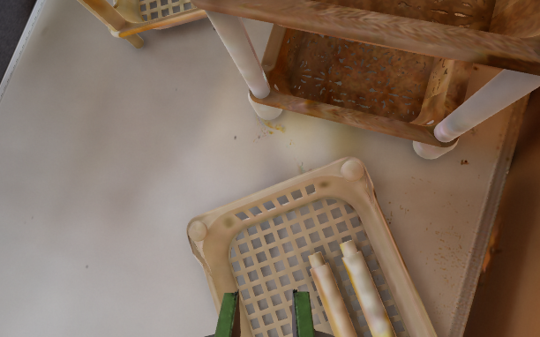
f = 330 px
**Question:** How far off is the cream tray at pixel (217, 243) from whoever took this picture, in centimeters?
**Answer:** 32.5 cm.

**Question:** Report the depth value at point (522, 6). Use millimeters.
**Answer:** Depth: 171 mm.

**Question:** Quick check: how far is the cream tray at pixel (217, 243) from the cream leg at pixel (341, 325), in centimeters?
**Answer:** About 13.5 cm apart.

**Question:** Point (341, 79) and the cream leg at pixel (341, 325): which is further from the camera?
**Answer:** Point (341, 79) is the farther one.

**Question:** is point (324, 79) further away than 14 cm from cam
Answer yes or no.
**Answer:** yes

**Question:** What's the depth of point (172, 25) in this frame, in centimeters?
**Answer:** 39.0 cm, roughly.

